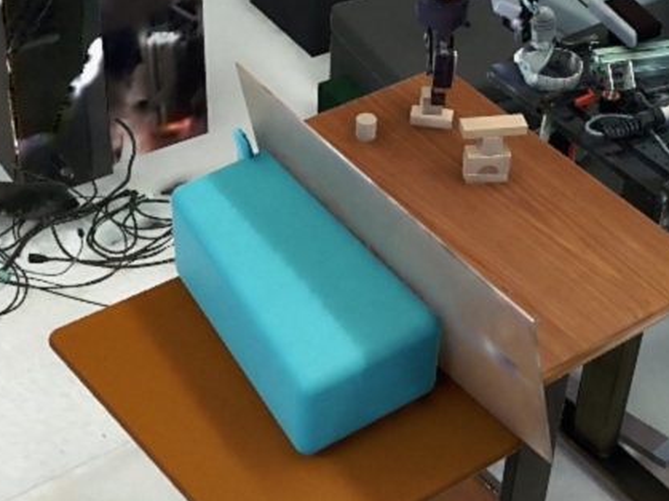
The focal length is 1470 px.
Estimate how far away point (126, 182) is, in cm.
312.9
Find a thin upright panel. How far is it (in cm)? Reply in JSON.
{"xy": [511, 383], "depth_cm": 182.2}
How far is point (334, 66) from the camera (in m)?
3.42
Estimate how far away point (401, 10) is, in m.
3.34
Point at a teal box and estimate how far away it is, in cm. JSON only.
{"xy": [262, 287], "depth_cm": 186.5}
